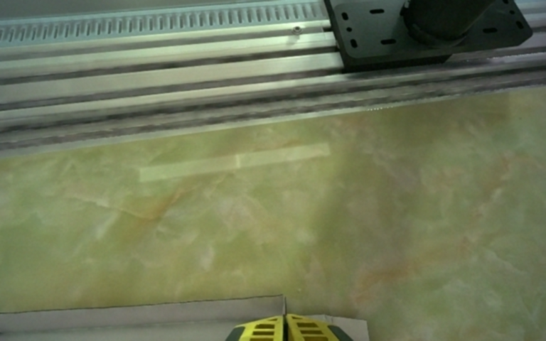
Taking depth into account, what's the distance between point (173, 202) and point (11, 273)?
12.3 cm
depth from camera for point (323, 293)
16.6 cm
Of the two, point (173, 202) and point (79, 143), which is closest to the camera?
point (173, 202)
What depth does the camera see point (8, 167) at?
18.6 cm
Please tell me the depth of point (175, 296) as seen from the camera.
16.1 cm
Tell me how far into the scene point (11, 273) sits, measured from the camera.
16.2 cm
Need depth of point (435, 183) from the camera.
19.7 cm
